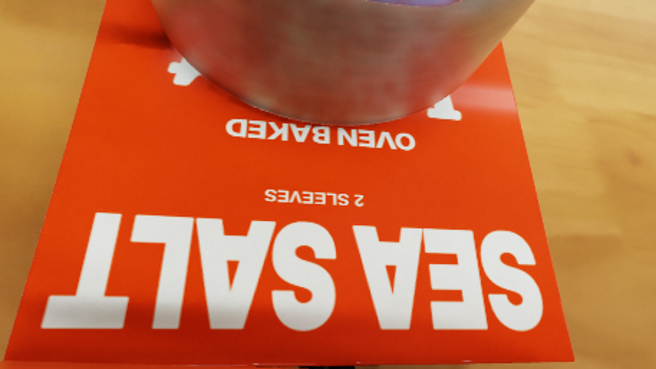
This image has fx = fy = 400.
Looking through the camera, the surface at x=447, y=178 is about 120 millimetres away.
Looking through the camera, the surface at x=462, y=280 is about 108 millimetres away.
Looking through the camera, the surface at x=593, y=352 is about 168 millimetres away.
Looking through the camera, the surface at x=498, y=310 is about 106 millimetres away.
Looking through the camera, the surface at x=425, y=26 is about 78 millimetres away.
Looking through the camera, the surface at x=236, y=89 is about 107 millimetres away.
